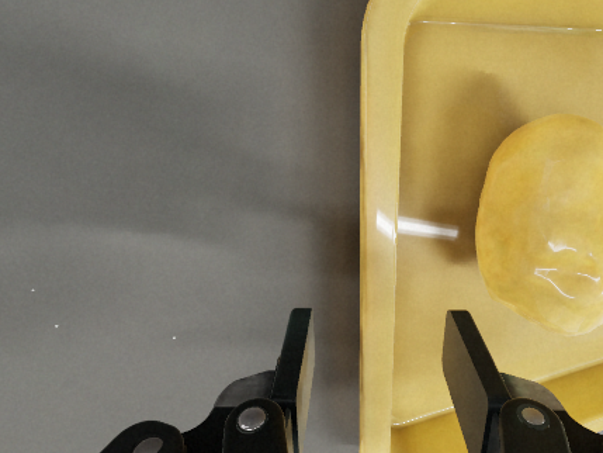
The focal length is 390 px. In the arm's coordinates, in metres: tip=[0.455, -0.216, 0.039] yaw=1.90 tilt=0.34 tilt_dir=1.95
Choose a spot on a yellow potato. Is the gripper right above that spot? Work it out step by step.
Yellow potato: at (572, 215)
Spot straight below the gripper: (321, 250)
Gap right in the picture ≈ 0.078 m
Gap up in the picture ≈ 0.029 m
Picture right, in the arm's axes = (cos(yaw), sin(yaw)) = (cos(1.90), sin(1.90)) = (-0.323, 0.946)
Picture up, in the arm's axes = (-sin(yaw), cos(yaw)) = (-0.946, -0.323)
Move = gap right × picture right + gap up × picture up = 0.078 × (-0.323, 0.946) + 0.029 × (-0.946, -0.323) = (-0.053, 0.064) m
Target = tip + move = (0.455, -0.216) + (-0.053, 0.064) = (0.402, -0.152) m
Length of the move = √((-0.053)² + 0.064²) = 0.083 m
Lined up (within 0.02 m)? 0.083 ≥ 0.02, so no
